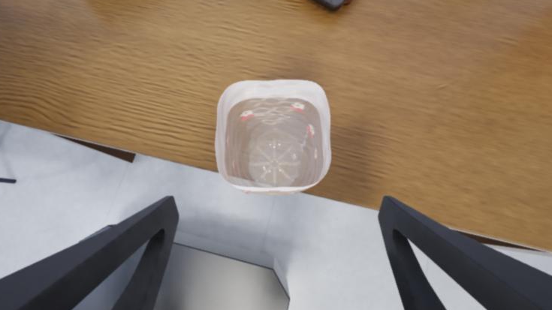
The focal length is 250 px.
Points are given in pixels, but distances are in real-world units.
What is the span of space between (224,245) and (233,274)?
0.183 metres

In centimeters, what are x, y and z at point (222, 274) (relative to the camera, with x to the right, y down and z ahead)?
(-14.4, 32.5, 66.9)

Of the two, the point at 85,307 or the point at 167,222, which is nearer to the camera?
the point at 167,222

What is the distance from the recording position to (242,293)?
25.87 inches

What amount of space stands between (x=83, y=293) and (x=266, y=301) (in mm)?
687

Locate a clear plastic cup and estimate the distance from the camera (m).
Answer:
(282, 144), 0.236 m

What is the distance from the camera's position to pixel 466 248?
2.68 inches

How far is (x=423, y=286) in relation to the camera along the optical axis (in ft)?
0.302

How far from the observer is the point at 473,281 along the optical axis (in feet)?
0.206

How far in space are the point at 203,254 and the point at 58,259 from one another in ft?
2.231

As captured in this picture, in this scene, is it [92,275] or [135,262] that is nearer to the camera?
[92,275]

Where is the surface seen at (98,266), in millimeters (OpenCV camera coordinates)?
(-49, 31, 68)

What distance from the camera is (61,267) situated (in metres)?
0.061

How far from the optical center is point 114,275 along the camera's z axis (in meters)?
0.670

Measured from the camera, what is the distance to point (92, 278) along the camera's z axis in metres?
0.066

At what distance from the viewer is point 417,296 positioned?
0.296 ft

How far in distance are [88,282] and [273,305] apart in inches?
27.18

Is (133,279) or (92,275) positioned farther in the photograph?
(133,279)
